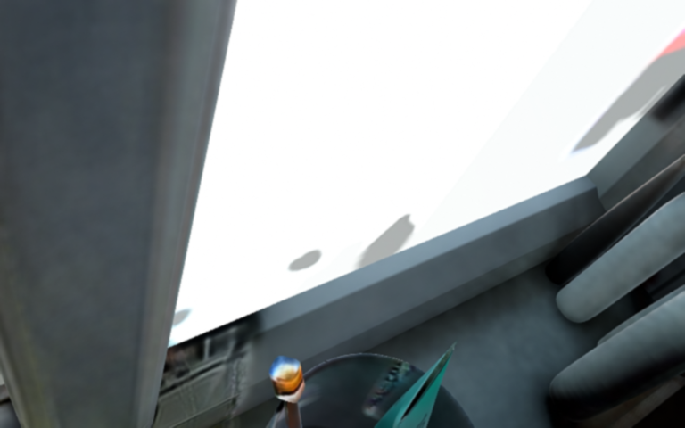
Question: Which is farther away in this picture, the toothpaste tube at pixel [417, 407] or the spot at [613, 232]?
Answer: The spot at [613, 232]

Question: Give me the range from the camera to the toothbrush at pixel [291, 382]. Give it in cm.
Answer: 27.0cm

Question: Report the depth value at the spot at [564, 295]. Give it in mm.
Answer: 558mm

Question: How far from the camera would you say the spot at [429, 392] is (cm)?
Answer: 29.2cm

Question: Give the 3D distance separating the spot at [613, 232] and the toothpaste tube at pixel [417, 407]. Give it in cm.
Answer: 30.9cm

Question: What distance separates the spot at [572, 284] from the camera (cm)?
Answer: 55.1cm

